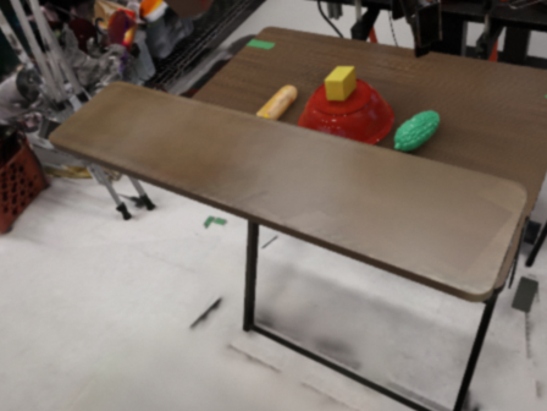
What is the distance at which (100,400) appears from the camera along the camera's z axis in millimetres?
1339

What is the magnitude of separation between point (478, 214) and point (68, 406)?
122.4 cm

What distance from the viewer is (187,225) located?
5.538 ft

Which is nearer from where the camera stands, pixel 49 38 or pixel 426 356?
pixel 426 356

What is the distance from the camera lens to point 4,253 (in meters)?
1.774

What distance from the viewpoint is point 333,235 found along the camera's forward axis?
527mm

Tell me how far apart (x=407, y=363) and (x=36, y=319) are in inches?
42.49

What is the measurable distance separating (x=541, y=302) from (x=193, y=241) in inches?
39.97

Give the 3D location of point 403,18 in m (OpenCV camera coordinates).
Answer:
(0.590, -0.843, 2.273)

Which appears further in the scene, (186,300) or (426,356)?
(186,300)

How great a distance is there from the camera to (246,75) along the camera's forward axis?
3.259 ft

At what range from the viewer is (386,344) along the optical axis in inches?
50.09

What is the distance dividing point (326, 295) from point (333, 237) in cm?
90.9

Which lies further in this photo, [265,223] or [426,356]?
[426,356]

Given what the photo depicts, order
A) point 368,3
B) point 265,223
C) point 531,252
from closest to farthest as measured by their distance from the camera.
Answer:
point 265,223 < point 368,3 < point 531,252

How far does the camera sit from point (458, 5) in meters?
0.941

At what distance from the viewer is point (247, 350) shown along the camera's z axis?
4.410ft

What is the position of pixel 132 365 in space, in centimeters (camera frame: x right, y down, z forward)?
(-37.4, 42.5, 138.8)

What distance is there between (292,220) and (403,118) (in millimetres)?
366

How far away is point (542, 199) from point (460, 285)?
1.187 metres

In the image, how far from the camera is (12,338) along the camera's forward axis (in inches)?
60.26

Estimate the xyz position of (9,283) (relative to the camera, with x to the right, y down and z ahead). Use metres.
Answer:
(-0.837, 0.246, 1.679)

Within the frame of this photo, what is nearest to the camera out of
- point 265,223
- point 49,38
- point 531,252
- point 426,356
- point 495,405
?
point 265,223
